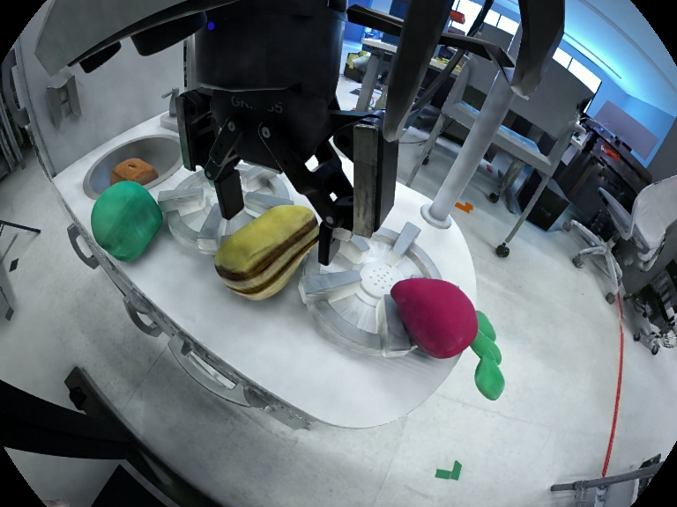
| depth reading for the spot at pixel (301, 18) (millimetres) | 74 |
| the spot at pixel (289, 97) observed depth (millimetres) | 107 |
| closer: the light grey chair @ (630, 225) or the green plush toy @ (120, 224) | green plush toy |
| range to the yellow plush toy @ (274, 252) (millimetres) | 178 |
